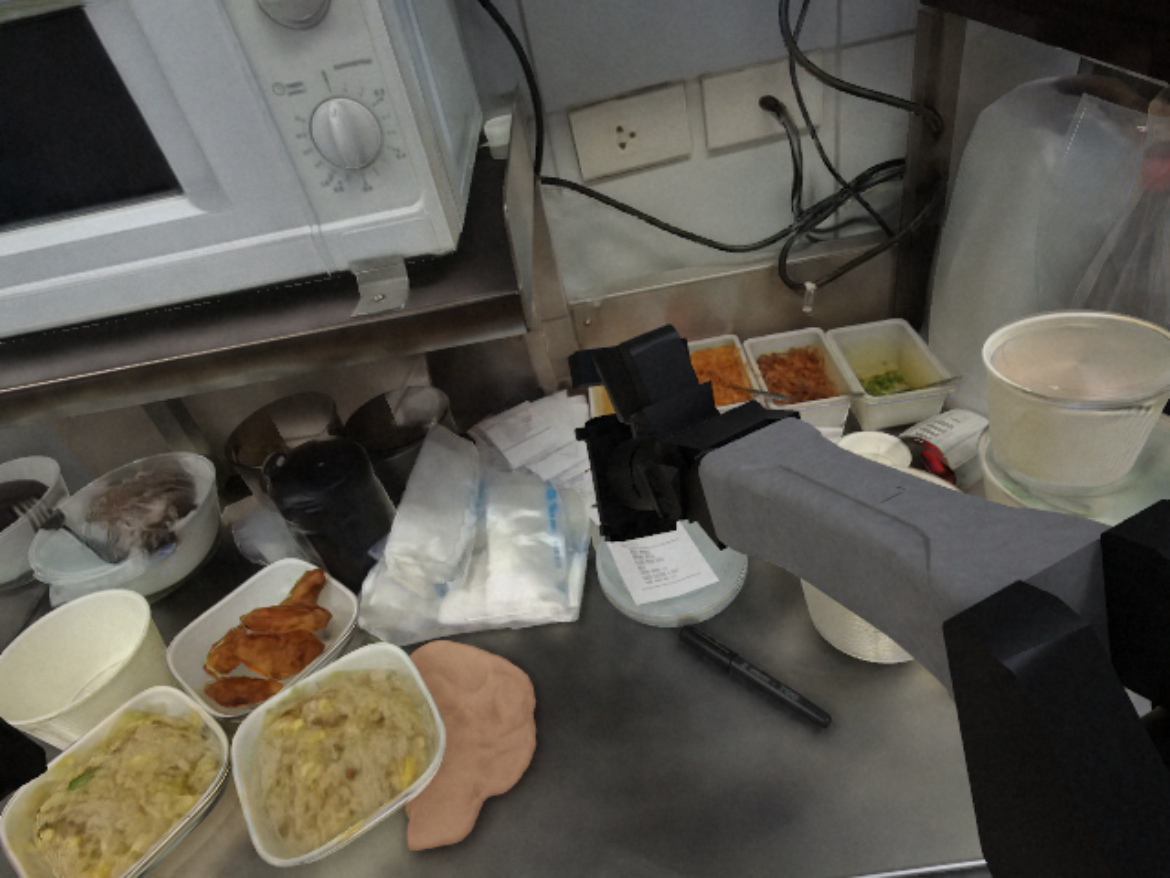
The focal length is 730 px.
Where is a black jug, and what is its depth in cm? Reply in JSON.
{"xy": [324, 480], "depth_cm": 66.1}
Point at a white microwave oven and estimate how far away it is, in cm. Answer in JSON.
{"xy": [287, 57], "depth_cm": 39.5}
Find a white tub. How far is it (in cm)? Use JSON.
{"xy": [83, 577], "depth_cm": 71.4}
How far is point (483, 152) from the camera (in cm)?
69.5
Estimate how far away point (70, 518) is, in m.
0.806
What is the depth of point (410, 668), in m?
0.605
